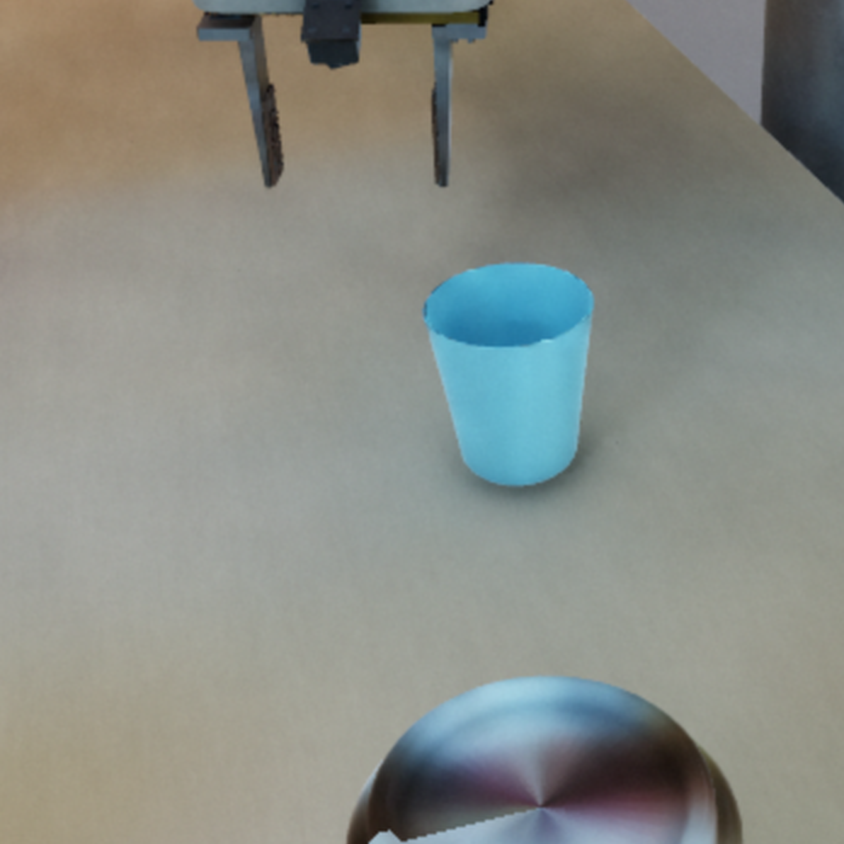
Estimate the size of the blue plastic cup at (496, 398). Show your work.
Real size ≈ 10.1 cm
Endpoints: (487, 480), (513, 262)
Apparent size = √((513 − 487)² + (480 − 262)²) = 220 px
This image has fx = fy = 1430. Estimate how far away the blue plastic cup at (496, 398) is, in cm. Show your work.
Depth = focal length × real size / apparent size = 1430 × 10.1 / 220 = 65.7 cm
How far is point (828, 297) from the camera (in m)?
0.78
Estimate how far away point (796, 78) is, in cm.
101.1
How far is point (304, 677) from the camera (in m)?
0.57
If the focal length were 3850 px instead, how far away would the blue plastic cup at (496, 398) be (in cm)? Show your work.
Depth = focal length × real size / apparent size = 3850 × 10.1 / 220 = 176.8 cm
